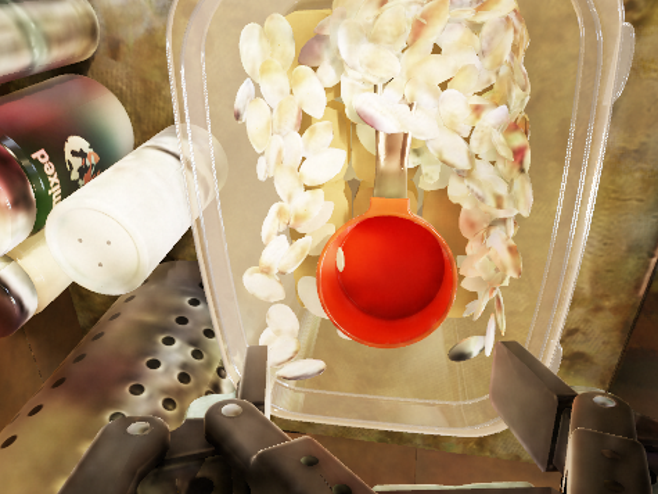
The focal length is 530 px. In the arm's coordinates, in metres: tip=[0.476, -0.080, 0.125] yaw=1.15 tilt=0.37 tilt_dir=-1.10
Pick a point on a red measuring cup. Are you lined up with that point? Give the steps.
Red measuring cup: at (383, 274)
Where the gripper would land: (389, 255)
Gap right in the image ≈ -0.002 m
Gap up in the image ≈ -0.008 m
Image right, in the arm's axes = (cos(yaw), sin(yaw)) = (cos(1.15), sin(1.15)) = (0.408, 0.913)
Image up, in the arm's axes = (-sin(yaw), cos(yaw)) = (-0.913, 0.408)
Move = gap right × image right + gap up × image up = -0.002 × (0.408, 0.913) + (-0.008) × (-0.913, 0.408) = (0.006, -0.005) m
New position = tip + move = (0.476, -0.080) + (0.006, -0.005) = (0.482, -0.085) m
Length of the move = √(0.006² + (-0.005)²) = 0.008 m
Lined up (within 0.02 m)? 0.008 < 0.02, so yes
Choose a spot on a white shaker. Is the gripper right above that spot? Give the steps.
White shaker: at (97, 237)
Where the gripper would land: (389, 255)
Gap right in the image ≈ -0.096 m
Gap up in the image ≈ 0.029 m
Image right, in the arm's axes = (cos(yaw), sin(yaw)) = (cos(1.15), sin(1.15)) = (0.408, 0.913)
Image up, in the arm's axes = (-sin(yaw), cos(yaw)) = (-0.913, 0.408)
Move = gap right × image right + gap up × image up = -0.096 × (0.408, 0.913) + 0.029 × (-0.913, 0.408) = (-0.066, -0.076) m
New position = tip + move = (0.476, -0.080) + (-0.066, -0.076) = (0.410, -0.156) m
Length of the move = √((-0.066)² + (-0.076)²) = 0.101 m
Lined up (within 0.02 m)? 0.101 ≥ 0.02, so no
